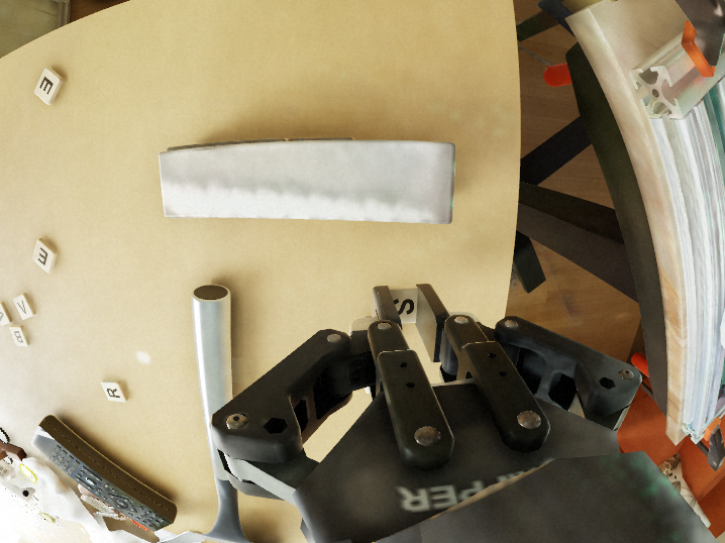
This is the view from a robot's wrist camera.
<question>where's the black remote control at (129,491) from the tool tip, lateral vertical and depth</question>
<answer>22.5 cm left, 20.7 cm down, 0.9 cm forward.</answer>
<question>How far laterally do the gripper fingers have to travel to be aligned with the white crumpled cloth at (58,493)?</question>
<answer>35.9 cm left.</answer>
<question>Operator here: in the gripper camera, should I jog up or down to aim at the spatula at (218,313)?</question>
<answer>Down.</answer>
<question>Where does the white crumpled cloth at (58,493) lie vertically with respect to the gripper's line of approach, according to the wrist camera?</question>
<answer>26.7 cm down.</answer>
<question>How far must you still advance to be level with the spatula at (218,313)?</question>
<answer>1.0 cm.</answer>
